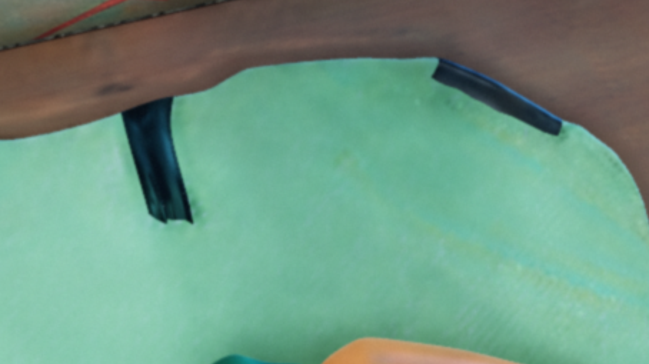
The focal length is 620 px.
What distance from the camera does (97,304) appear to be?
18.6 cm

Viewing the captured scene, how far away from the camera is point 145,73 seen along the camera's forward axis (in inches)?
7.93

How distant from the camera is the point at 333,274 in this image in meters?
0.193

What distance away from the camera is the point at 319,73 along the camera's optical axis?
20.2 centimetres

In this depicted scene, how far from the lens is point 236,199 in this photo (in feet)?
0.638

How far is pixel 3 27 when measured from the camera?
196 millimetres

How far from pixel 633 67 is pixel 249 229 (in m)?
0.143

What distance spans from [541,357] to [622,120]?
0.276 feet

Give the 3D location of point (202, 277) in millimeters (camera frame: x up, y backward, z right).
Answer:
(-29, -190, -37)

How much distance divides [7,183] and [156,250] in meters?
0.050

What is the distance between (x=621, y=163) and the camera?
203mm

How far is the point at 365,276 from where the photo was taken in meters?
0.194

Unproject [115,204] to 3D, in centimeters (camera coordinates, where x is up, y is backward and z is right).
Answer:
(-0.7, -19.1, -6.4)

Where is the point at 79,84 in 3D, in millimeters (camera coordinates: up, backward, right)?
(31, -199, -79)

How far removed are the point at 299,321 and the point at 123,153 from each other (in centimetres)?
7.5

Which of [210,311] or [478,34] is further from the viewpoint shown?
[478,34]

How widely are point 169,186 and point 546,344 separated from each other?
0.413 ft

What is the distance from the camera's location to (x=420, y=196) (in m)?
0.199

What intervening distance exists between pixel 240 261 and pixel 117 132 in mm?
56
